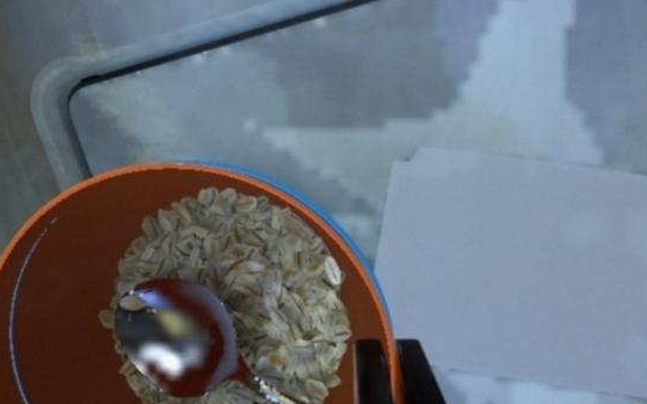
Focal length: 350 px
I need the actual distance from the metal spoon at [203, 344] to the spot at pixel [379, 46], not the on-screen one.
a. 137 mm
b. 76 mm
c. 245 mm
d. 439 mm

a

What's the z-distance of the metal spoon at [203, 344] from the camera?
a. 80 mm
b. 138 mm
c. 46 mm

b

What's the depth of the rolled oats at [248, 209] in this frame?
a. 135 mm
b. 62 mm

a

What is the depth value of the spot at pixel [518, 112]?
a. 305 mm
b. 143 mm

b

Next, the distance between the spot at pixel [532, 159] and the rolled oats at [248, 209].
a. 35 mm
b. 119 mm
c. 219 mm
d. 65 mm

b

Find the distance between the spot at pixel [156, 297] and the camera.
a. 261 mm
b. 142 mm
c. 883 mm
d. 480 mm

b

